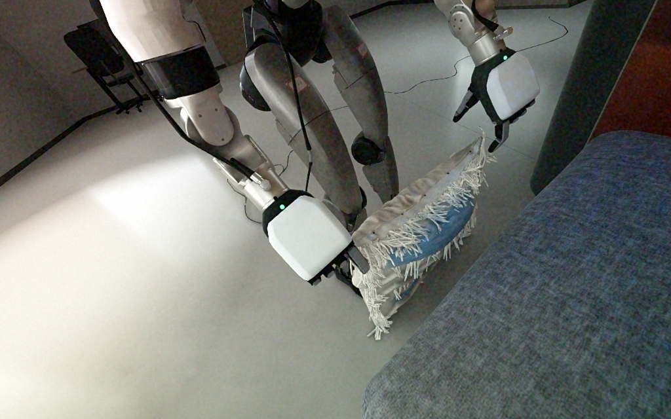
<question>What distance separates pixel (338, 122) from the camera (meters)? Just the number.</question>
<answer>1.77</answer>
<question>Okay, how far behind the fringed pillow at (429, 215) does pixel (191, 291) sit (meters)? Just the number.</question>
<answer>0.52</answer>
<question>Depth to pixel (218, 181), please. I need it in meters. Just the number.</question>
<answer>1.60</answer>
